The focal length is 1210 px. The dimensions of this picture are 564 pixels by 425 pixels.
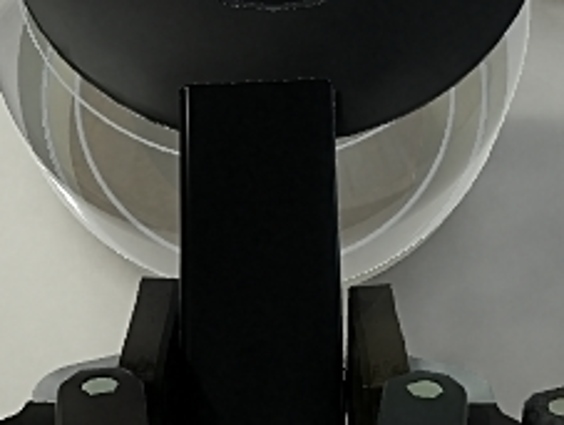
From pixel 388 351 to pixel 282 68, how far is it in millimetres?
52

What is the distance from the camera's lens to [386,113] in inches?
7.92

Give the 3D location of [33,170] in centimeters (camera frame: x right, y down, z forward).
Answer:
(-7.0, -1.2, 34.0)

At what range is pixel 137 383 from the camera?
16.5 centimetres

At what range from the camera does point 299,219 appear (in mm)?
192

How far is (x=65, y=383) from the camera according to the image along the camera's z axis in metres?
0.165

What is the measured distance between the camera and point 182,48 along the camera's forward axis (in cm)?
20.3

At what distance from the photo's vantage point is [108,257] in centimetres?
33.2

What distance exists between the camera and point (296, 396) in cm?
18.5

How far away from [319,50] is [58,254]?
0.151m

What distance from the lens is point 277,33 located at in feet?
0.667

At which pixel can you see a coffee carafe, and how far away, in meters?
[222,45], 0.203 meters

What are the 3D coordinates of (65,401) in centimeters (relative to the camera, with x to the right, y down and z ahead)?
(-2.8, 2.5, 16.1)
